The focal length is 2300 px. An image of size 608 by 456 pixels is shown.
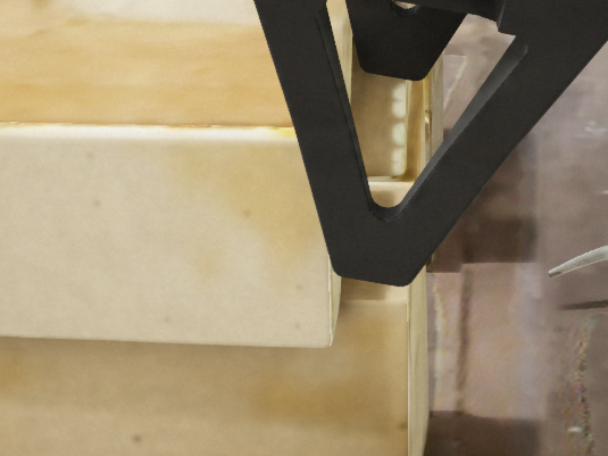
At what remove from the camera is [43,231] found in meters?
0.48

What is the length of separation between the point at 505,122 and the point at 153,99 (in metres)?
0.10

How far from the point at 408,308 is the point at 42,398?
0.09m

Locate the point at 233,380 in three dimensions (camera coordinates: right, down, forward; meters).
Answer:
(-0.016, 0.034, 0.513)

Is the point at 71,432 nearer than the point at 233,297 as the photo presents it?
No

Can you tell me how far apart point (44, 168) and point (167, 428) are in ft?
0.25

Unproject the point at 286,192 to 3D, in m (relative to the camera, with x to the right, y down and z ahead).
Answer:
(-0.003, -0.007, 0.468)

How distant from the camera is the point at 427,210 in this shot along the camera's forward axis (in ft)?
1.36

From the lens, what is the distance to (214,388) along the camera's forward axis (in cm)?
51.4

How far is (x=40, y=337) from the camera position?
490 millimetres

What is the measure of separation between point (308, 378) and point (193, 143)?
0.233ft

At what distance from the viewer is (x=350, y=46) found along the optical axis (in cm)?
53.5

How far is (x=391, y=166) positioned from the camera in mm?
557

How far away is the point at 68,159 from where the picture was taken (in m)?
0.47

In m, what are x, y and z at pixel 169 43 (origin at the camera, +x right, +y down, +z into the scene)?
(-0.030, -0.041, 0.508)

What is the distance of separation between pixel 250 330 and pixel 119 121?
0.171ft

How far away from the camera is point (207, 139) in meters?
0.47

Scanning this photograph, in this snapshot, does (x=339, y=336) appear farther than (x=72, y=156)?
Yes

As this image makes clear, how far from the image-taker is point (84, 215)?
18.74 inches

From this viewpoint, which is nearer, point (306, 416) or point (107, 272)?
point (107, 272)

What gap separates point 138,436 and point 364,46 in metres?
0.10
